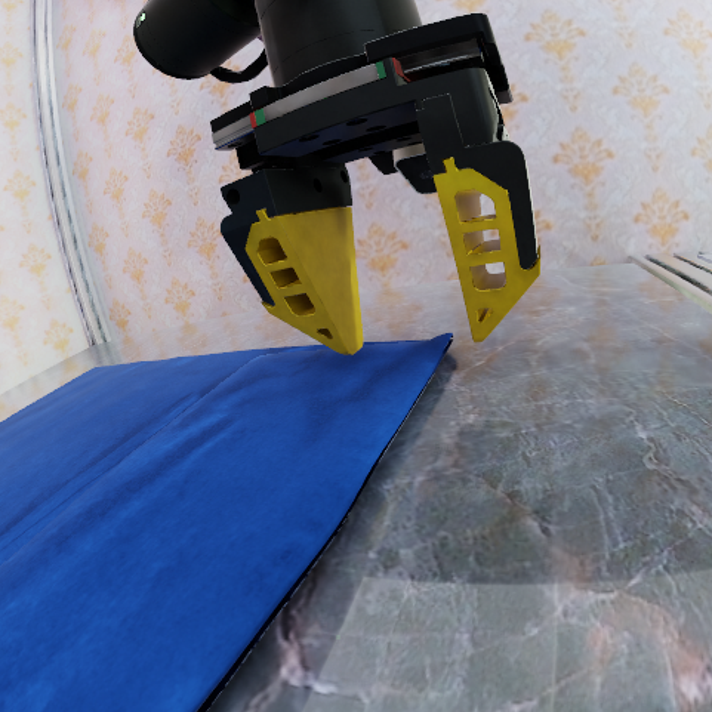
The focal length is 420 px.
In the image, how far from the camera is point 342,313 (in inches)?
6.29

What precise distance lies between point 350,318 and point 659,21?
42.2 centimetres

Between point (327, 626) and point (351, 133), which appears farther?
point (351, 133)

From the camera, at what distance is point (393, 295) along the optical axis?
13.57 inches

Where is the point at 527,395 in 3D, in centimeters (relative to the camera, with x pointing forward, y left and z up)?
(13.2, -5.7, -1.3)

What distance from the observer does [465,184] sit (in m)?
0.104

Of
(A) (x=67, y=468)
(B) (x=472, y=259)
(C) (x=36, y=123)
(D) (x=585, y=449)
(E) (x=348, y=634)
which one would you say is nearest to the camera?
(E) (x=348, y=634)

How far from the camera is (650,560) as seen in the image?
5.8 centimetres

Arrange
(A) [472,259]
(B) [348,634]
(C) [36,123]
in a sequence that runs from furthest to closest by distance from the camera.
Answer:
1. (C) [36,123]
2. (A) [472,259]
3. (B) [348,634]

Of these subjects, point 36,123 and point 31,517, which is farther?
point 36,123

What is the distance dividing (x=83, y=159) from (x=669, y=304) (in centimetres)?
72.6

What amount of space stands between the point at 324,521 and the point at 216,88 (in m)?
0.499

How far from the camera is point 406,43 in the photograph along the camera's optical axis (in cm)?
8.9

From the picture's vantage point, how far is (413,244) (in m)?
0.405

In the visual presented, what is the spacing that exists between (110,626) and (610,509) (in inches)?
4.23

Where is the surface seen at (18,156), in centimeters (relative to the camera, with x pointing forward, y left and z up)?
(45.7, 52.8, 31.6)

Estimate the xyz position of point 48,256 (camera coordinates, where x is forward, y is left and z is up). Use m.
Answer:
(0.525, 0.482, 0.159)

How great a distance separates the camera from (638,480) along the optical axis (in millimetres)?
79

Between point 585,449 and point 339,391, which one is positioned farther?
point 339,391

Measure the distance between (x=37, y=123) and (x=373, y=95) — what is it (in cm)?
70.9

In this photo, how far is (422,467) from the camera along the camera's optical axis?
110 mm

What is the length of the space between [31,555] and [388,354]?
156mm

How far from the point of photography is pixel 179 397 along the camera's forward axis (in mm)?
196
